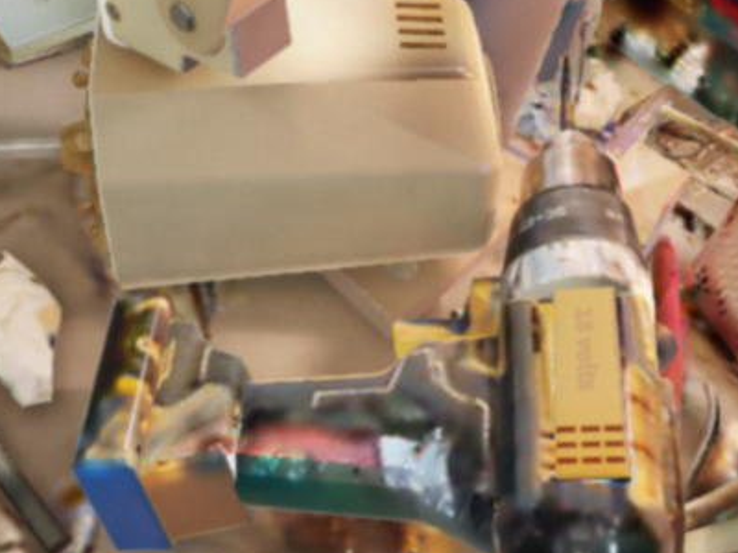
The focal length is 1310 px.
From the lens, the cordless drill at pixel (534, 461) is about 420 millimetres away.
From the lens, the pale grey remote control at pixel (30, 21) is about 646 millimetres away.
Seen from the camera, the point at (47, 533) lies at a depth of 472 millimetres.
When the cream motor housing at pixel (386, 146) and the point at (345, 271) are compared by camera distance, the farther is the point at (345, 271).
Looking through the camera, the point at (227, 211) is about 513 millimetres away.
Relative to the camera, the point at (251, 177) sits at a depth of 502 millimetres.
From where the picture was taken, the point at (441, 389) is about 453 millimetres away.
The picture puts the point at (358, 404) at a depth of 454 millimetres.
